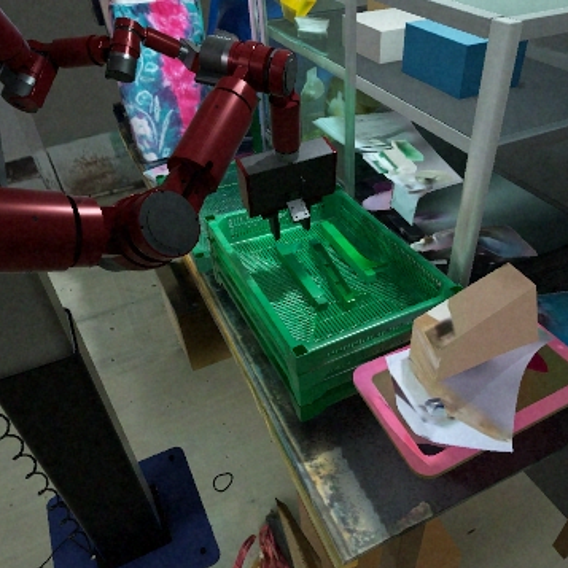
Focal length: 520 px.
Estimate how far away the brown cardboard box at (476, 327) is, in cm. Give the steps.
Physical size ≈ 19.6 cm
Endpoints: (415, 363), (536, 294)
Size in the image = sqrt((536 - 415)^2 + (363 - 294)^2) = 139 px
Depth = focal length * physical size / size in the image = 520 * 19.6 / 139 = 73.3 cm
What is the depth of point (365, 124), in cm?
118.9
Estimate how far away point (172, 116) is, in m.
1.471
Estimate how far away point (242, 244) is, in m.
1.020
